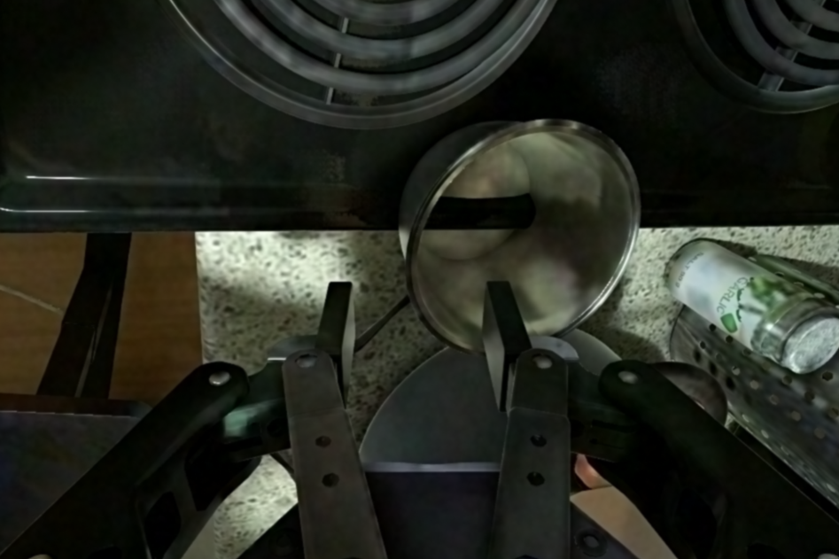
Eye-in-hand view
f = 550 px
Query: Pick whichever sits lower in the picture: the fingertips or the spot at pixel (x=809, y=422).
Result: the spot at pixel (x=809, y=422)
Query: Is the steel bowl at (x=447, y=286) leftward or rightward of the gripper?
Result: right
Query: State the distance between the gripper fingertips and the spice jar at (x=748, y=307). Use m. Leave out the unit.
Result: 0.259
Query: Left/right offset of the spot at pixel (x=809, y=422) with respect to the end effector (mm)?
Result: 241 to the right
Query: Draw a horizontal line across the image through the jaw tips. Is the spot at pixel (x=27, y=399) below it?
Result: yes
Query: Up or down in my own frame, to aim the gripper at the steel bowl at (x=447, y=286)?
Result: down
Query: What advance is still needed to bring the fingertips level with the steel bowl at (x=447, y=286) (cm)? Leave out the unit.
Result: 8.3
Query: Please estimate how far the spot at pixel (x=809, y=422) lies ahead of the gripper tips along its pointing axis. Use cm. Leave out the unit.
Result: 10.0
